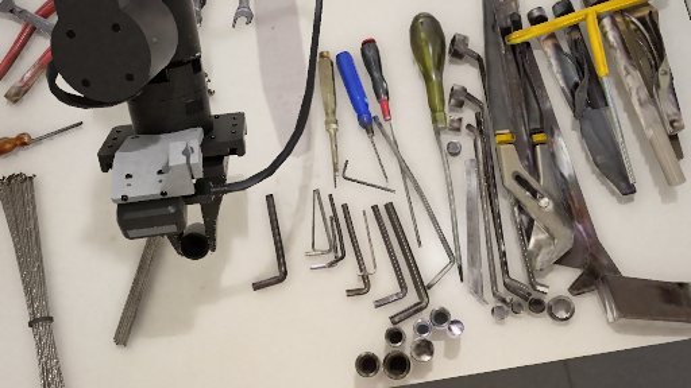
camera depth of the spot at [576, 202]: 24.1 in.
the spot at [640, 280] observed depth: 22.2 in.
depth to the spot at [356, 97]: 25.9 in.
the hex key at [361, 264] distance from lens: 24.6 in.
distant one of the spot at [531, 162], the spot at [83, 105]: The spot at [531, 162].
